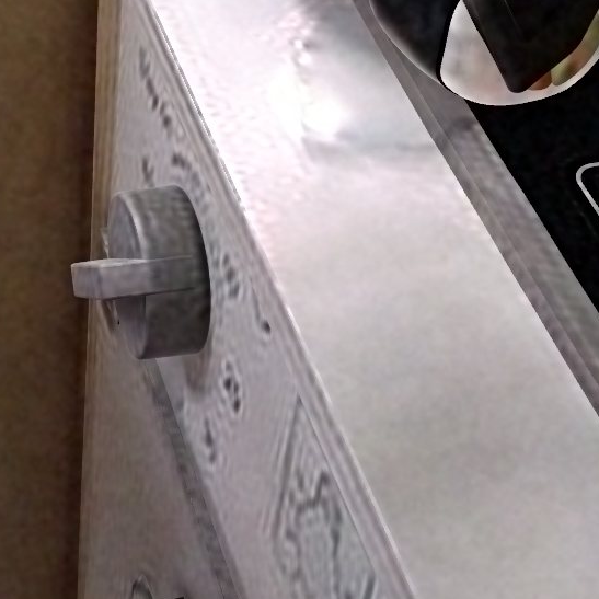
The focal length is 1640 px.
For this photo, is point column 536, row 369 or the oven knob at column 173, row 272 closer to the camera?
point column 536, row 369
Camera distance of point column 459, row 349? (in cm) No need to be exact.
~27 centimeters
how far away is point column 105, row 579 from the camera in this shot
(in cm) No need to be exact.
~52 centimeters
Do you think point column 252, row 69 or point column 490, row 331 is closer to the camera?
point column 490, row 331
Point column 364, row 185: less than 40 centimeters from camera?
yes
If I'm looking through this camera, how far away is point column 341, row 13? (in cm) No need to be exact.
~34 centimeters
